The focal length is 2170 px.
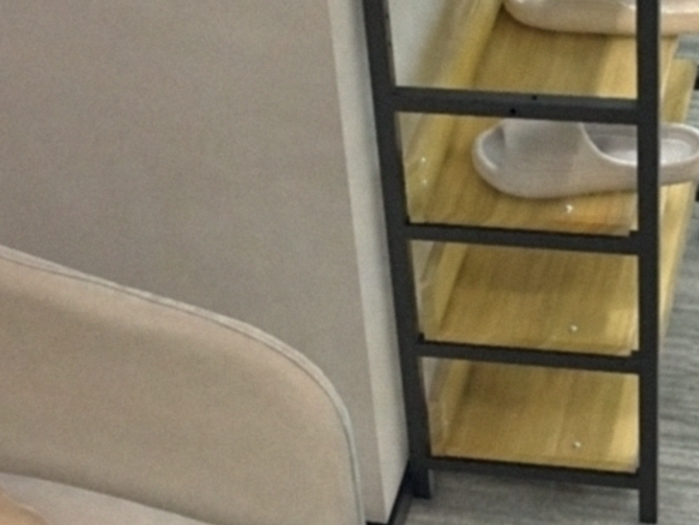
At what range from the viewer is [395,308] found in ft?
8.383

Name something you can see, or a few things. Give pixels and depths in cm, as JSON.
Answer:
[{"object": "shoe rack", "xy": [560, 315], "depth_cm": 257.0}]

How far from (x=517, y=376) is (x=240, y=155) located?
2.003ft

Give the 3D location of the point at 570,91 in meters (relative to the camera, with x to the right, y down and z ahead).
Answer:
(0.265, -0.206, 2.594)

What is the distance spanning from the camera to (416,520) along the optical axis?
2.745 meters

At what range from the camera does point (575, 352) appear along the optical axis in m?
2.546

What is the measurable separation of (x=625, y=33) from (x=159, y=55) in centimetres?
66.4

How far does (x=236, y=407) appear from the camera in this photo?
2184 mm

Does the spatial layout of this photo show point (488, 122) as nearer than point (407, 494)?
Yes

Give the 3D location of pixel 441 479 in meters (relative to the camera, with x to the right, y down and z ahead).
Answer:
(0.119, 0.278, 2.794)

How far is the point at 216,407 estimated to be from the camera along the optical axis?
7.181 feet

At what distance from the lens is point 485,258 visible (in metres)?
2.662

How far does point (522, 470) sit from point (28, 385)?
0.723 m

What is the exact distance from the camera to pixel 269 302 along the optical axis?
247.8 cm

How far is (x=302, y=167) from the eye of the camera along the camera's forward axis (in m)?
2.332

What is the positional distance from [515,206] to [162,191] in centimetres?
39.4
